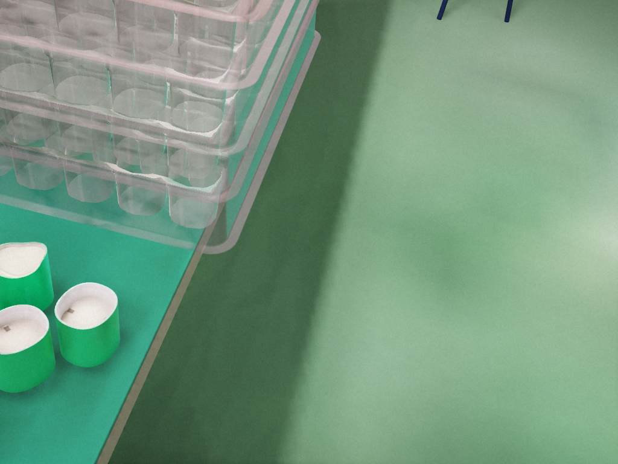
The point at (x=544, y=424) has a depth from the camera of 1.28 m.
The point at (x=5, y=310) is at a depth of 0.33 m.
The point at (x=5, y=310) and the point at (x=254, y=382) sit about 0.96 m from each other.
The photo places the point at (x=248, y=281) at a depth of 1.44 m.
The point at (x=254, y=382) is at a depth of 1.25 m.
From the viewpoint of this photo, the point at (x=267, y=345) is 1.32 m away.
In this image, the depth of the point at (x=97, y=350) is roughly 0.34 m.
